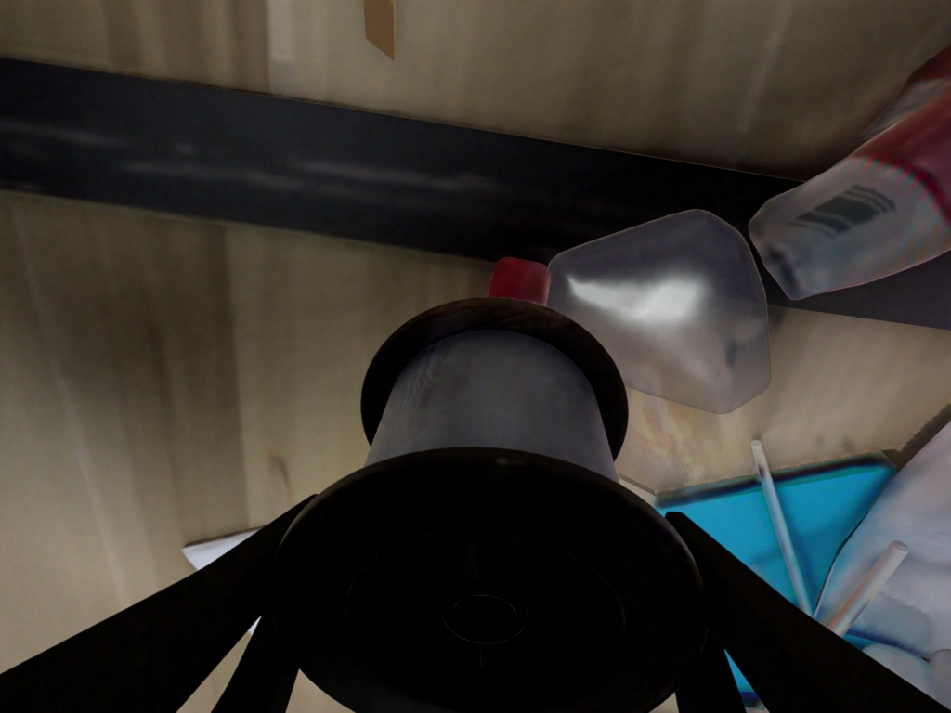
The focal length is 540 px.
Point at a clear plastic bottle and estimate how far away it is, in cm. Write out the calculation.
Position in the image: (675, 318)
Edge pixels: (631, 227), (692, 407)
Span in pixels = √((692 − 631)² + (407 − 227)²) = 190 px
True span ≈ 6.5 cm
Depth = focal length × true span / span in pixels = 540 × 6.5 / 190 = 18.5 cm
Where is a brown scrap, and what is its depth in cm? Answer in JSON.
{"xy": [383, 32], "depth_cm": 17.9}
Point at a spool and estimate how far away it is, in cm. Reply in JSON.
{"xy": [436, 602], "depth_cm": 9.5}
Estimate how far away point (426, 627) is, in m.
0.106
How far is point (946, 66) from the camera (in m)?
0.148
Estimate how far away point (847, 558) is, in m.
0.247
